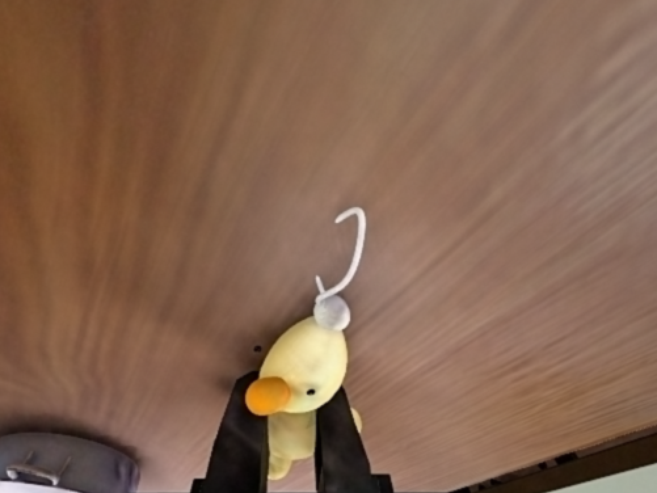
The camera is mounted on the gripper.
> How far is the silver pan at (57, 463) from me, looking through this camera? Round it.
12 centimetres
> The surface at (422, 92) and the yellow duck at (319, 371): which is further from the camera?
The yellow duck at (319, 371)
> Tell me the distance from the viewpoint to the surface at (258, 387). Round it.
8 centimetres
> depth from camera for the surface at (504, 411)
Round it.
15 centimetres
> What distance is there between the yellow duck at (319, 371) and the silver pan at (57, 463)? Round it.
17 centimetres
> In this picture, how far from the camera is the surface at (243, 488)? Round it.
7 centimetres
